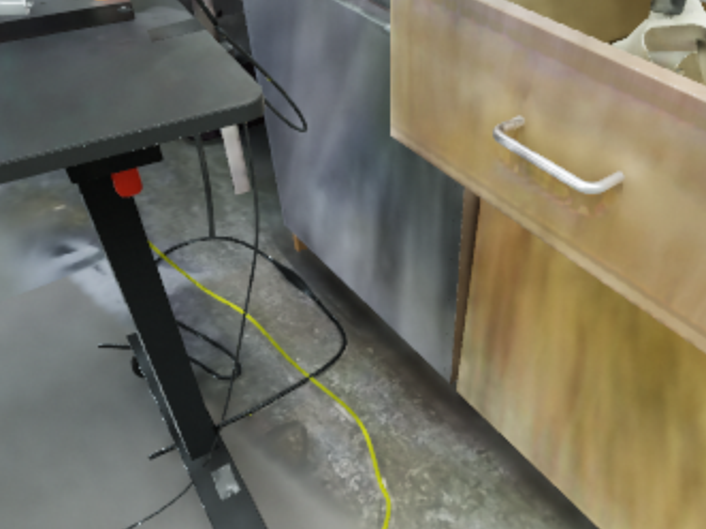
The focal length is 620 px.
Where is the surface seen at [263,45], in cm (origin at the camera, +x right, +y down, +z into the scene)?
(-15.4, -38.6, 116.7)

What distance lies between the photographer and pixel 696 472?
27.19 inches

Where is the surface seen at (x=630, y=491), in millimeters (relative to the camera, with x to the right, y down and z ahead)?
(382, 313, 807)

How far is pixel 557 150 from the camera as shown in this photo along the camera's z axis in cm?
48.7

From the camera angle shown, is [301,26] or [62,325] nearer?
[301,26]

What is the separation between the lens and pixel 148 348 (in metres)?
0.872

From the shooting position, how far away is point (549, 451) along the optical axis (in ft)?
3.076

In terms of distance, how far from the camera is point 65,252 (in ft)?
5.270

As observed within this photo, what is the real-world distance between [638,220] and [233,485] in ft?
2.611

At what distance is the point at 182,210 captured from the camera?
1.727 metres

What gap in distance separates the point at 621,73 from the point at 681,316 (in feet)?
0.594

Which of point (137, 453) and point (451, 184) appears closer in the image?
point (451, 184)

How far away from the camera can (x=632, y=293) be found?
47.5cm

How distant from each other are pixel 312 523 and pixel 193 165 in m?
1.185

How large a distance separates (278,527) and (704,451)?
0.681 m

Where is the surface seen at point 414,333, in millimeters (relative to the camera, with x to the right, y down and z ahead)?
(116, 130, 1152)

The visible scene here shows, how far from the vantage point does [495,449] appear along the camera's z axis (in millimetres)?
1123

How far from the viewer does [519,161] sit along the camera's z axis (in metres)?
0.529

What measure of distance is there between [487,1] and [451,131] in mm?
126

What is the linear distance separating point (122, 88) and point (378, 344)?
36.92 inches

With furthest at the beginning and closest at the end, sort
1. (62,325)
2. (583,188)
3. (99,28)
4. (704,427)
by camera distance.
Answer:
(62,325)
(704,427)
(99,28)
(583,188)

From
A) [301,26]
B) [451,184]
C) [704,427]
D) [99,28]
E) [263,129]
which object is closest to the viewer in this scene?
[99,28]

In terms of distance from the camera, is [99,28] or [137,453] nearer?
[99,28]
